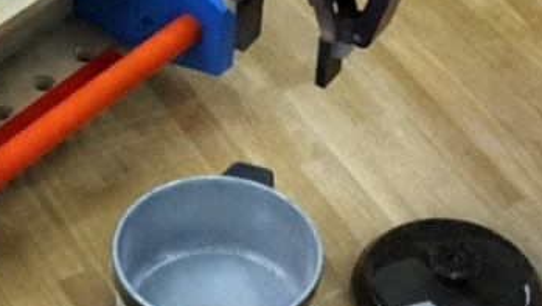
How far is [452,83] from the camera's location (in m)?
1.405

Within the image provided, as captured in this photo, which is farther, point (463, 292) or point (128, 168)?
point (128, 168)

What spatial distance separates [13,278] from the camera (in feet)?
4.083

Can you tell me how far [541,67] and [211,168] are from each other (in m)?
0.260

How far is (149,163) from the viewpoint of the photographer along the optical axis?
1325 millimetres

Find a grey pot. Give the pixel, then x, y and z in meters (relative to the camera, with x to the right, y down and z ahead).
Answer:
(191, 281), at (-0.049, 0.080, 1.249)

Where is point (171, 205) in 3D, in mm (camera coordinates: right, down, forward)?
(-61, 32, 1239)

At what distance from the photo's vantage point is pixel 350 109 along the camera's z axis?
137.8cm

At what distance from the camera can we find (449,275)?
1226 mm

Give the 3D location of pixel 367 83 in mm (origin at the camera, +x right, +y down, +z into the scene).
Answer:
(67, -49, 1398)

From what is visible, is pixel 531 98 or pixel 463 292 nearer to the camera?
pixel 463 292

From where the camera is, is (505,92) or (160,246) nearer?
(160,246)

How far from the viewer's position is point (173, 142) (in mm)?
1342

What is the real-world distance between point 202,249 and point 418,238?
136 millimetres

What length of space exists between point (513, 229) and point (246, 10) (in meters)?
0.245

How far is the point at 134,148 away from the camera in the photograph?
133.5cm

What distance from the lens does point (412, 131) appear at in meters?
1.367

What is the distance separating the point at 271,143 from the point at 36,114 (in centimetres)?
15.7
